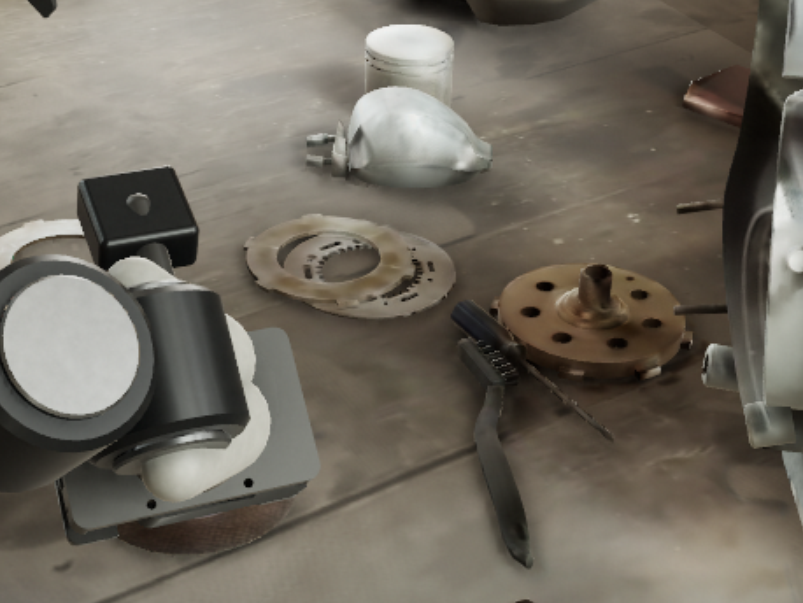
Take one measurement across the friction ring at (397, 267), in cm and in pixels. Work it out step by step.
Physical size ≈ 9.9 cm
Edges: (247, 251), (415, 269)
Apparent size = sqrt((415 - 247)^2 + (269 - 251)^2) = 169 px
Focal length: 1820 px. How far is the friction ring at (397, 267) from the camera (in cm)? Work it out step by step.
Distance from the camera = focal length * physical size / apparent size = 1820 * 9.9 / 169 = 106.6 cm
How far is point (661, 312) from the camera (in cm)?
100.7
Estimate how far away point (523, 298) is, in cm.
101.5
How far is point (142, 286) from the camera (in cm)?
62.2
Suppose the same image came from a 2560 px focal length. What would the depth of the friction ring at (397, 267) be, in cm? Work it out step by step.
Distance from the camera = focal length * physical size / apparent size = 2560 * 9.9 / 169 = 150.0 cm
